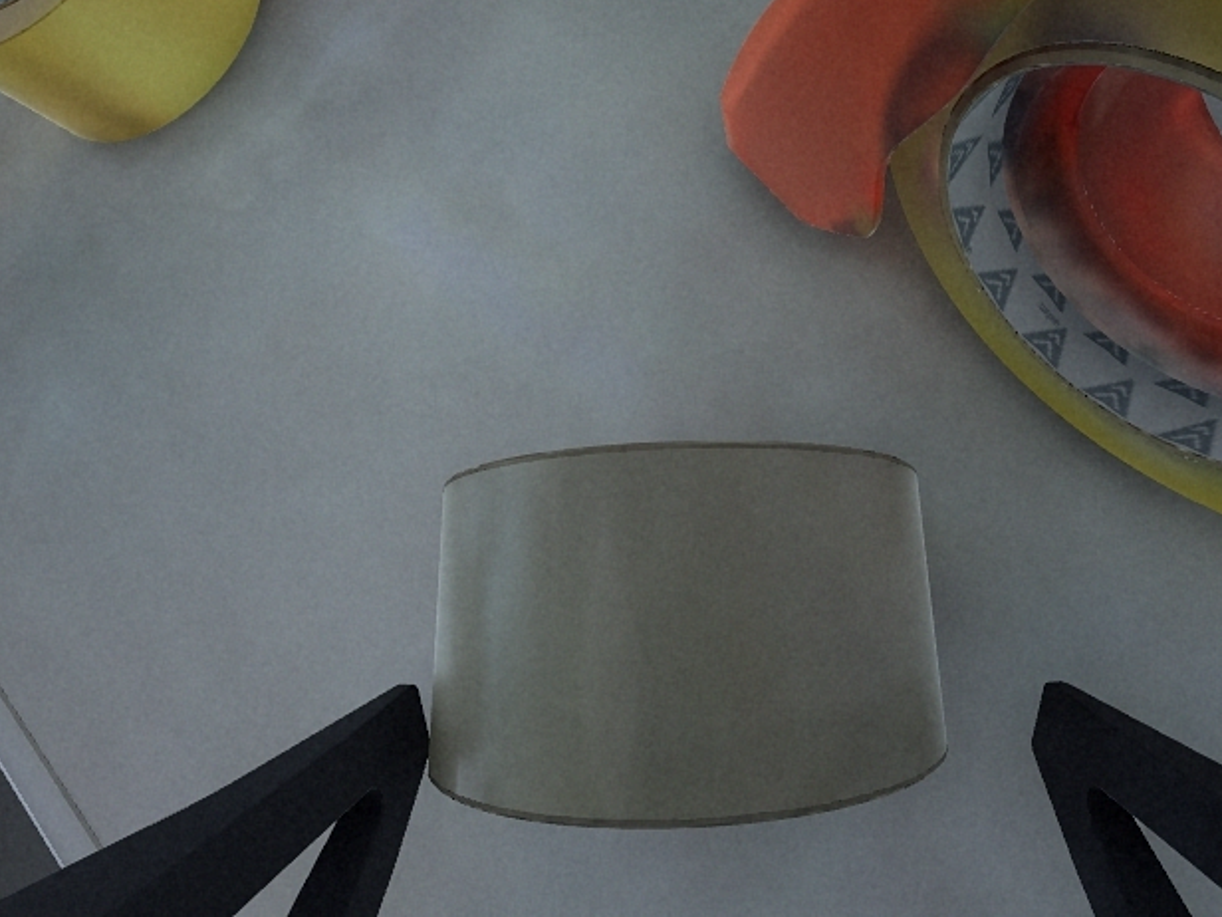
The beige tape roll seen at column 705, row 576 width? Give it in cm. No need to be exact. 4
How long is the beige tape roll seen at column 705, row 576, measured along its longest visible side? Give it in cm. No need to be exact. 7
